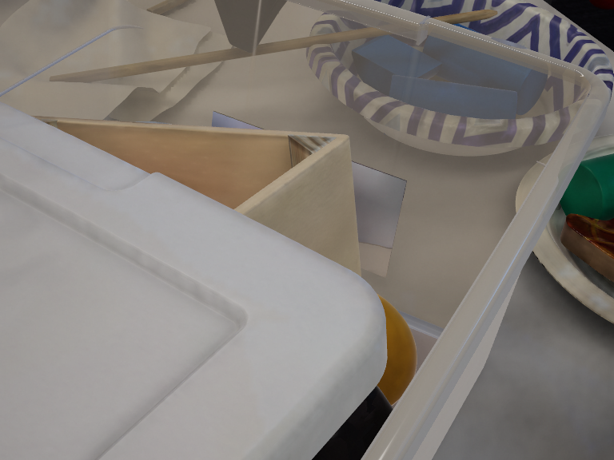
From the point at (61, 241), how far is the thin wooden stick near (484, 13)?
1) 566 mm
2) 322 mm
2
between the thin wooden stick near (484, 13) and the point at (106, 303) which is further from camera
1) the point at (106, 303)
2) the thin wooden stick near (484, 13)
2
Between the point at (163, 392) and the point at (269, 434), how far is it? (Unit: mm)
23 mm
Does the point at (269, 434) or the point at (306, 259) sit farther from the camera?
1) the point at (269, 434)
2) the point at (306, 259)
2
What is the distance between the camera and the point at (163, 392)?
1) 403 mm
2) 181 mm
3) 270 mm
2
